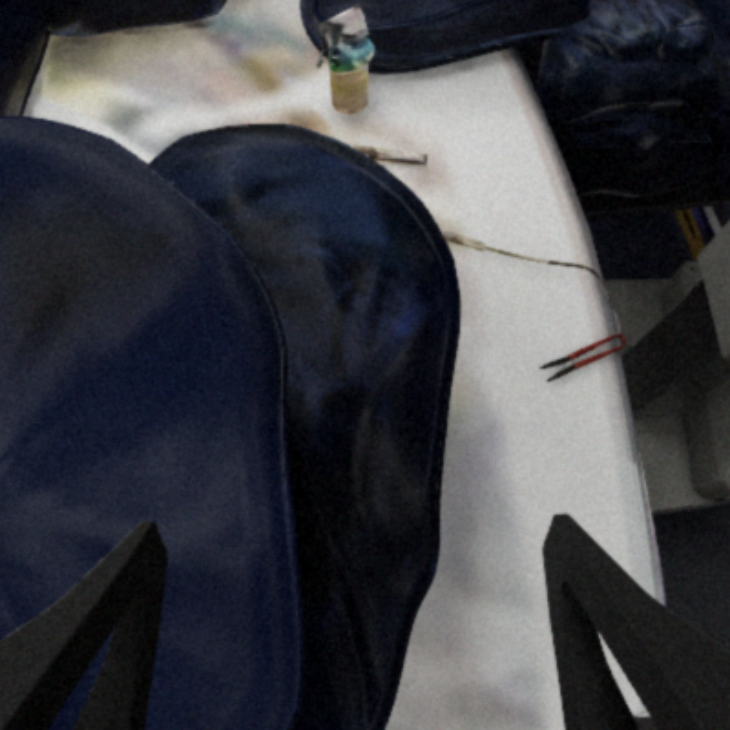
[request] Would the hand remain short of the spot at pixel (300, 135) following a 30 in forward move along its axis?
[reply] No
[request] Would the gripper have to move left or right to meet the spot at pixel (300, 135)?
[reply] Left
[request] In the left-right direction, how far is the spot at pixel (369, 360) from the fingers?
[reply] Right 0.2 in
[request] Are you pointing at the spot at pixel (278, 393) closely enough that the miss is under 1 in?
[reply] No
